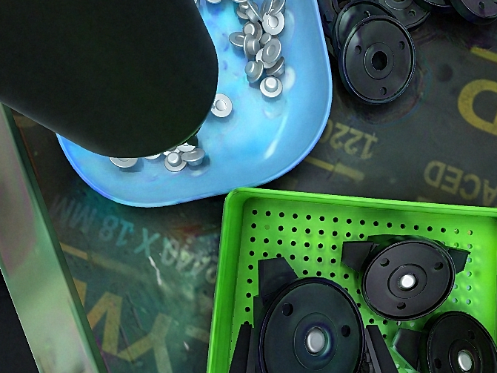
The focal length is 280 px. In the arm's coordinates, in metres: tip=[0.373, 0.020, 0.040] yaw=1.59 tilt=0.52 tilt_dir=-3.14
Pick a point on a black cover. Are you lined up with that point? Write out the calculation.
Black cover: pixel (360, 38)
Going straight down, the gripper lands at: (303, 320)
Gap right in the picture ≈ 0.031 m
Gap up in the picture ≈ 0.146 m
Picture right, in the arm's axes = (cos(yaw), sin(yaw)) = (cos(1.59), sin(1.59)) = (-0.019, 1.000)
Picture up, in the arm's axes = (-sin(yaw), cos(yaw)) = (-1.000, -0.019)
Move = gap right · picture right + gap up · picture up = 0.031 · (-0.019, 1.000) + 0.146 · (-1.000, -0.019) = (-0.147, 0.028) m
New position = tip + move = (0.373, 0.020) + (-0.147, 0.028) = (0.226, 0.048) m
Length of the move = √((-0.147)² + 0.028²) = 0.150 m
Lined up (within 0.02 m)? 0.150 ≥ 0.02, so no
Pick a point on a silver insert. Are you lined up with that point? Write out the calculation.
Silver insert: pixel (255, 69)
Going straight down, the gripper lands at: (303, 320)
Gap right in the picture ≈ -0.025 m
Gap up in the picture ≈ 0.135 m
Picture right, in the arm's axes = (cos(yaw), sin(yaw)) = (cos(1.59), sin(1.59)) = (-0.019, 1.000)
Picture up, in the arm's axes = (-sin(yaw), cos(yaw)) = (-1.000, -0.019)
Move = gap right · picture right + gap up · picture up = -0.025 · (-0.019, 1.000) + 0.135 · (-1.000, -0.019) = (-0.135, -0.028) m
New position = tip + move = (0.373, 0.020) + (-0.135, -0.028) = (0.238, -0.008) m
Length of the move = √((-0.135)² + (-0.028)²) = 0.138 m
Lined up (within 0.02 m)? 0.138 ≥ 0.02, so no
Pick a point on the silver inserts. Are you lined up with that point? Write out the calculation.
Silver inserts: pixel (270, 50)
Going straight down, the gripper lands at: (303, 320)
Gap right in the picture ≈ -0.016 m
Gap up in the picture ≈ 0.143 m
Picture right, in the arm's axes = (cos(yaw), sin(yaw)) = (cos(1.59), sin(1.59)) = (-0.019, 1.000)
Picture up, in the arm's axes = (-sin(yaw), cos(yaw)) = (-1.000, -0.019)
Move = gap right · picture right + gap up · picture up = -0.016 · (-0.019, 1.000) + 0.143 · (-1.000, -0.019) = (-0.143, -0.019) m
New position = tip + move = (0.373, 0.020) + (-0.143, -0.019) = (0.230, 0.001) m
Length of the move = √((-0.143)² + (-0.019)²) = 0.144 m
Lined up (within 0.02 m)? 0.144 ≥ 0.02, so no
